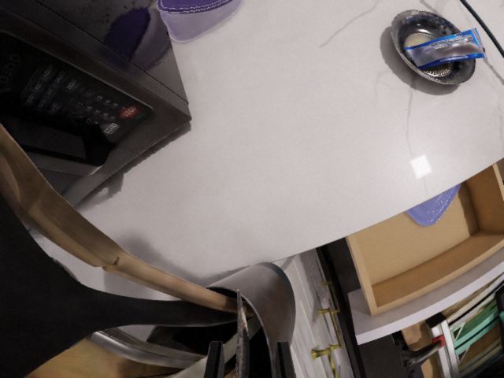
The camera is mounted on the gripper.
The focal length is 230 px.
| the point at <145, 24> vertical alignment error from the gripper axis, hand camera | 302 mm up. |
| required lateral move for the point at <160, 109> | Left. |
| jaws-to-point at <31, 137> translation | 252 mm left, 131 mm up, 101 mm forward. |
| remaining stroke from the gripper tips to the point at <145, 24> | 219 mm. |
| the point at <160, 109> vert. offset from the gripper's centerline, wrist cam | 153 mm up. |
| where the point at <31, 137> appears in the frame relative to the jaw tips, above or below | Above. |
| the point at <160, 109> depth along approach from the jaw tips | 181 mm. |
